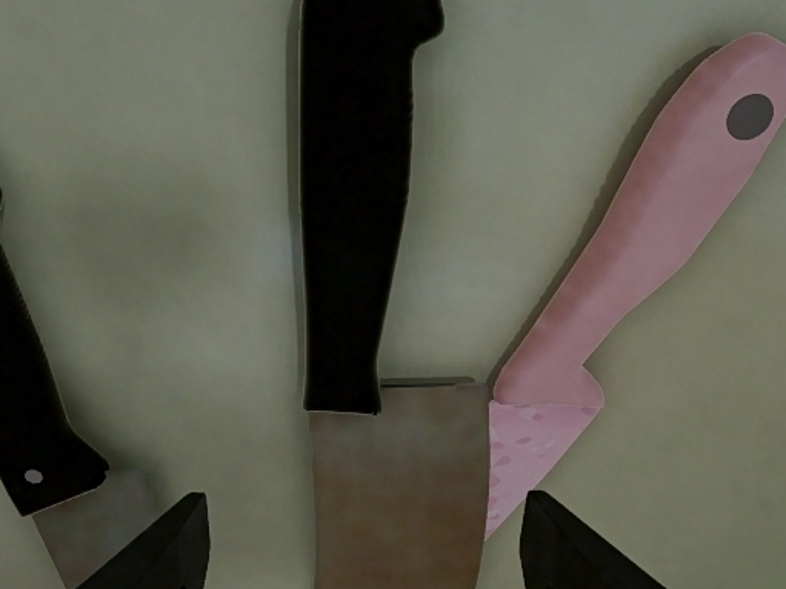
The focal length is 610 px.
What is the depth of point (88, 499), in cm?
20.9
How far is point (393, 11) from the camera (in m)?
0.134
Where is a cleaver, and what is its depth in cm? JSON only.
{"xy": [428, 505], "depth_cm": 21.1}
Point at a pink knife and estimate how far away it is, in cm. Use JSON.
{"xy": [714, 102], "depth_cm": 14.4}
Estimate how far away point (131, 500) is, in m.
0.209
